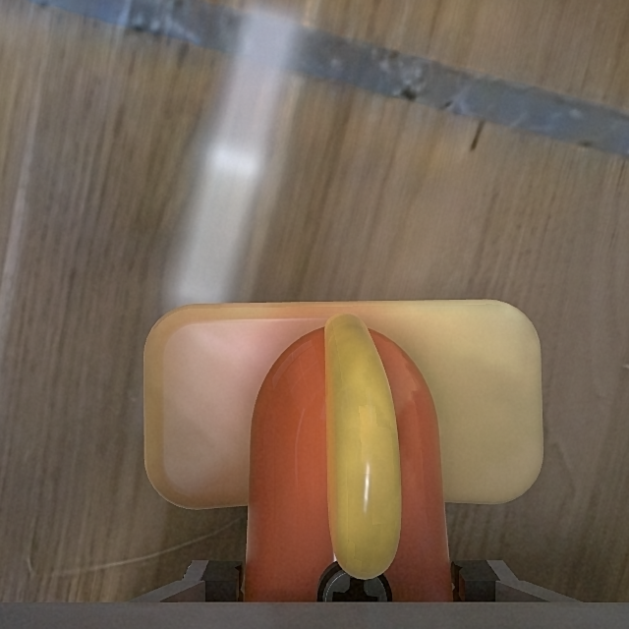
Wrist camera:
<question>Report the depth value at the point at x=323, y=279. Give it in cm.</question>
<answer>28.8 centimetres.</answer>
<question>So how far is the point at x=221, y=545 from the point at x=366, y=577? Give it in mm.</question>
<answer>214 millimetres.</answer>
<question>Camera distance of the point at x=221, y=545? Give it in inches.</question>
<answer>11.9 inches.</answer>
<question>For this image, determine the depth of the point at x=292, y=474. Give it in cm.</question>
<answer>15.6 centimetres.</answer>
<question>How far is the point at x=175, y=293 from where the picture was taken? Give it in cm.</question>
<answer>28.9 centimetres.</answer>
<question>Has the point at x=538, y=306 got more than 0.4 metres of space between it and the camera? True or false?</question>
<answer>False.</answer>
